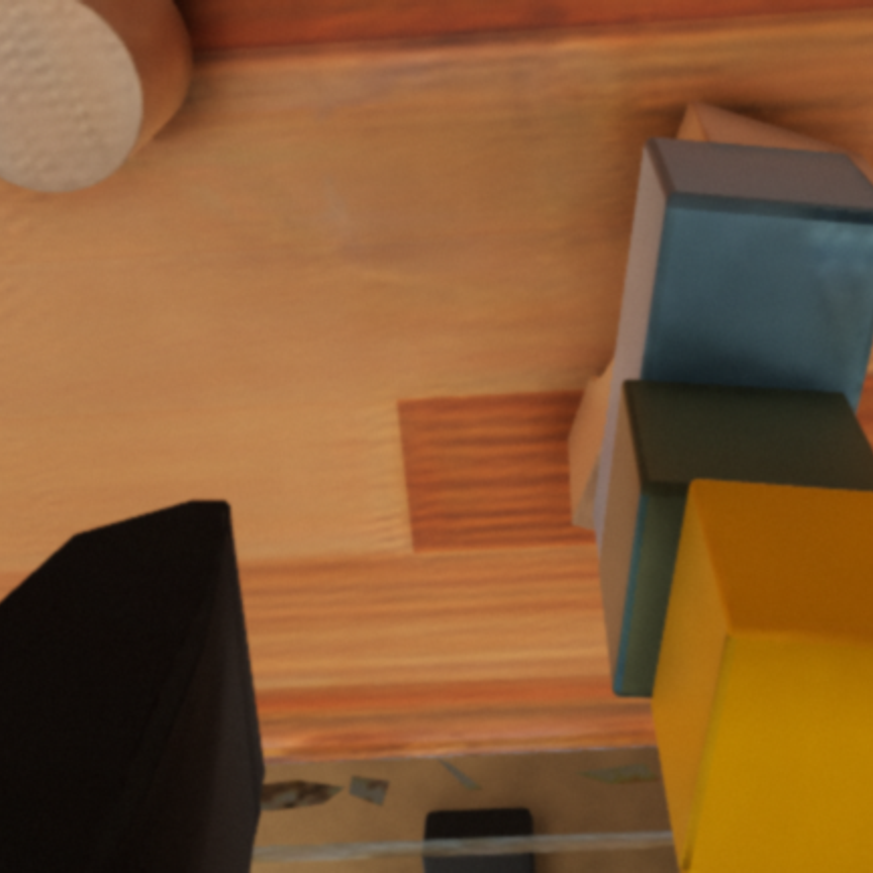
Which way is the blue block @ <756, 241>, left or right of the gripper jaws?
right
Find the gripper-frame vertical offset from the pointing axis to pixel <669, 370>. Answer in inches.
Move 0.4in down.
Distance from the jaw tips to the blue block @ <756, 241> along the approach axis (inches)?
That'd be 2.9in.
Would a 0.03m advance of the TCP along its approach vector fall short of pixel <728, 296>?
yes
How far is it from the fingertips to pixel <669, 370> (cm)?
The gap is 7.6cm.
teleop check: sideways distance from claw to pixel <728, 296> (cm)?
Estimate: 1.9cm right.
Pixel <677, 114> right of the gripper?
yes
